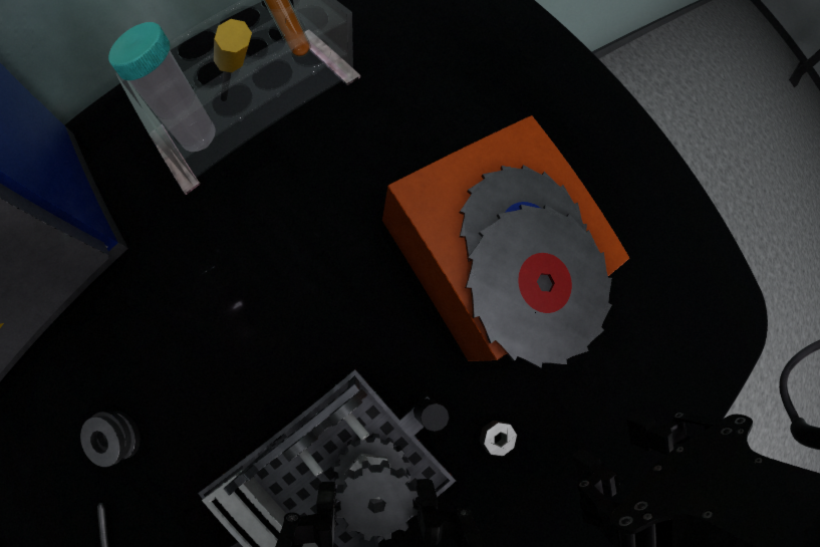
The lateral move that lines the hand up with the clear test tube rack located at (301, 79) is 4.9 cm to the left.
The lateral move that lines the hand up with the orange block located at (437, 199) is 3.6 cm to the right.
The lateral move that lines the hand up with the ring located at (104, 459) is 18.3 cm to the left.
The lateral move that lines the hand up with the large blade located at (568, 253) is 11.2 cm to the right.
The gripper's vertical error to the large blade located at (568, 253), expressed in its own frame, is 11.8 cm up.
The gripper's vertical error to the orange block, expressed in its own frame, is 14.7 cm up.
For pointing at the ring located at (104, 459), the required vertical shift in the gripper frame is down.
